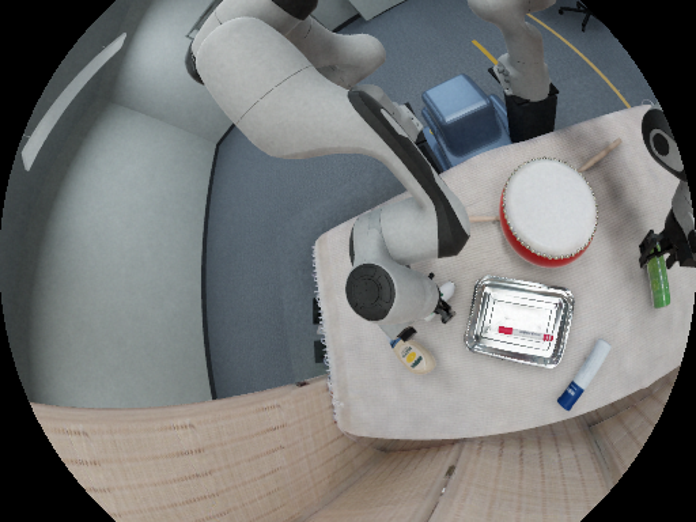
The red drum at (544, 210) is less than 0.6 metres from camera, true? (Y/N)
Y
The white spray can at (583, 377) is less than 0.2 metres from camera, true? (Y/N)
N
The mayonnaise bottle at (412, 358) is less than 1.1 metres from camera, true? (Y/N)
Y
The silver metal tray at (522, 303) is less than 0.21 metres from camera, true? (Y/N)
N
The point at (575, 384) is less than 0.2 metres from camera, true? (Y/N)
N
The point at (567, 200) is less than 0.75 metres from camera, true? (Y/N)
Y
